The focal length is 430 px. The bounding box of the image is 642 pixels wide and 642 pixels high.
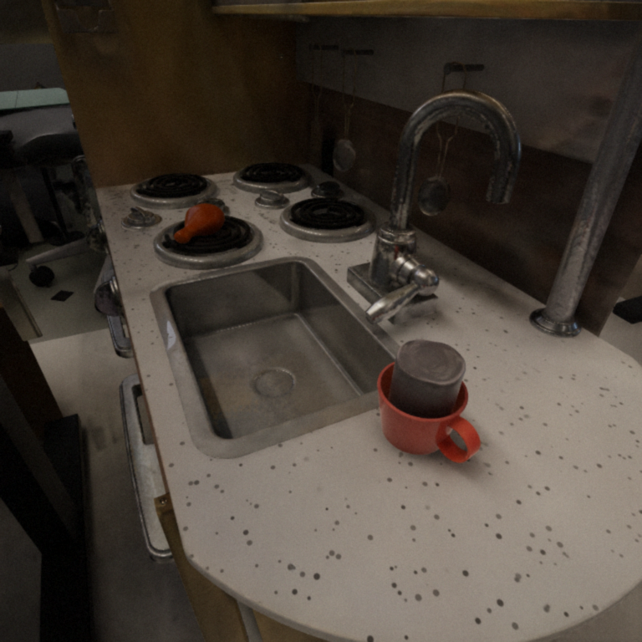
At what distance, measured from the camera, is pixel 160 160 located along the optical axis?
0.728m

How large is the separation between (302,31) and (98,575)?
973 millimetres

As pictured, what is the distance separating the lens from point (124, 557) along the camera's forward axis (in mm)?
775

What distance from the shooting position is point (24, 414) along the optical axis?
3.065 feet

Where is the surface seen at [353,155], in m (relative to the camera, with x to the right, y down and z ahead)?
(0.045, -0.230, 0.603)

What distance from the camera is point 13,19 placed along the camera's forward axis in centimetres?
73.2

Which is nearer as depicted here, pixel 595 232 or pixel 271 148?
pixel 595 232

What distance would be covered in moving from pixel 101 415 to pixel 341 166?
83.0 cm

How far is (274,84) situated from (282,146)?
4.09 inches

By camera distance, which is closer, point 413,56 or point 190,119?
point 413,56

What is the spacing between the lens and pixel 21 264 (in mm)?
1648

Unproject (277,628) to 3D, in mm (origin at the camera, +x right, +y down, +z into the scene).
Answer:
(-44, 307, 434)

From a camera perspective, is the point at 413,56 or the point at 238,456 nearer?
the point at 238,456

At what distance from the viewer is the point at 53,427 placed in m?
0.959

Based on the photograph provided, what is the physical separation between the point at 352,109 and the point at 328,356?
417 millimetres

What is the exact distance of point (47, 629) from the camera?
0.650 metres

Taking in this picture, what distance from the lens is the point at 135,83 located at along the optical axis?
0.656 meters
